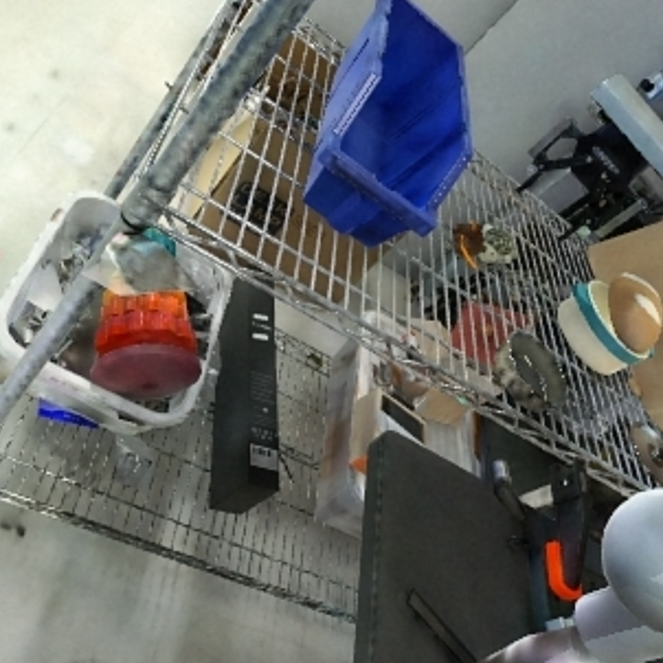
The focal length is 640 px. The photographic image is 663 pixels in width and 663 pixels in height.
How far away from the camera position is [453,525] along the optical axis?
1.602ft

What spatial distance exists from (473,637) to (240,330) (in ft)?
2.746

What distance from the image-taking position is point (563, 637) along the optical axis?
25.8 cm

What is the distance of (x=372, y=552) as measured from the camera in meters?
0.431

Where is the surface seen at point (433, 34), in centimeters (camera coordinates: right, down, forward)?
(13.4, -39.5, 82.1)

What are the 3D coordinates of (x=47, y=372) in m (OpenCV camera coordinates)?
(-0.388, 0.053, 0.876)

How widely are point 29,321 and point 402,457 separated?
634 millimetres

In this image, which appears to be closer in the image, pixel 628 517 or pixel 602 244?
pixel 628 517

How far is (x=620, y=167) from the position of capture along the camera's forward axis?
2.400 ft

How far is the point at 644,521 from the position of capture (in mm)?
223

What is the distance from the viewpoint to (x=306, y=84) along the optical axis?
62.18 inches

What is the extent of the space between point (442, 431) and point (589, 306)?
534mm

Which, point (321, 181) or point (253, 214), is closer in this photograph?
point (321, 181)

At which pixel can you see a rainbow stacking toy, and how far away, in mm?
(128, 380), 894 mm

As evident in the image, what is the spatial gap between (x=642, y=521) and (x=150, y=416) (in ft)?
2.664

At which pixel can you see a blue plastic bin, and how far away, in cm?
[396,102], 88.8 cm

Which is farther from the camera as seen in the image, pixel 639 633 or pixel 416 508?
pixel 416 508

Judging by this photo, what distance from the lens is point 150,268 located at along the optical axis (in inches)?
21.40

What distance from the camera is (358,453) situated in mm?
1075
